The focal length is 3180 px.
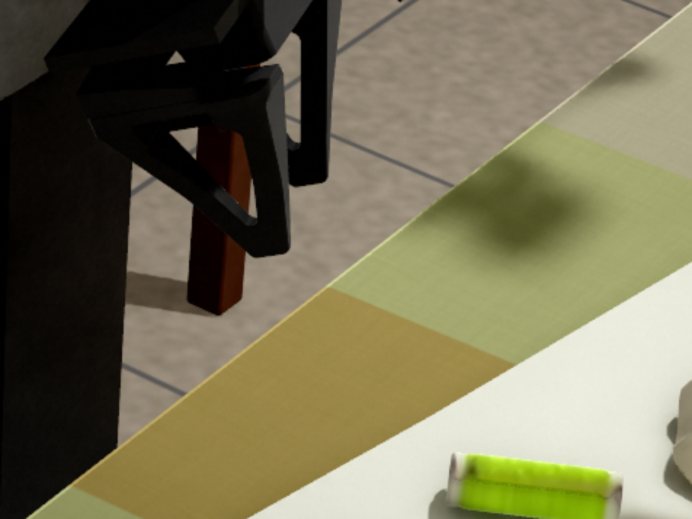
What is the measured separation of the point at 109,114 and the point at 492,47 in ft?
6.411

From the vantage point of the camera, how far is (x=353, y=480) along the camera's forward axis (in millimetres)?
1209

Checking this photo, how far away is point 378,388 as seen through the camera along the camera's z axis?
4.157ft

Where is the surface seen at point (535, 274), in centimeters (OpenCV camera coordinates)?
(8.0, 0.6, 134.5)

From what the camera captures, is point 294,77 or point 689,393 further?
point 294,77

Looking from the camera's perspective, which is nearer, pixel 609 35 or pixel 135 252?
pixel 135 252

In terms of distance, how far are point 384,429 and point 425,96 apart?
1.681 meters

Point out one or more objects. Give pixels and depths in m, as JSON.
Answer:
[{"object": "neon green thread spool", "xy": [502, 477], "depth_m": 1.189}]

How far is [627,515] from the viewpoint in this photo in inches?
47.50

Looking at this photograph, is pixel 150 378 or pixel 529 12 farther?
pixel 529 12

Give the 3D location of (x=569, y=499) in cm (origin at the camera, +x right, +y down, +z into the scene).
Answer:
(8.3, 9.0, 118.8)

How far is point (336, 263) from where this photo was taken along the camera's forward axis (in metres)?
2.671

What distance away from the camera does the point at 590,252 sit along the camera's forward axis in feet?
4.469

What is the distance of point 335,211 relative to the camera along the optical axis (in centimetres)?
273.8

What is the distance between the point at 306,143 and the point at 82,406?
0.577 m

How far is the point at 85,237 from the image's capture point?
161.5cm

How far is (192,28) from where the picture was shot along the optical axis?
3.366 feet

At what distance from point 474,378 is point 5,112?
0.337 m
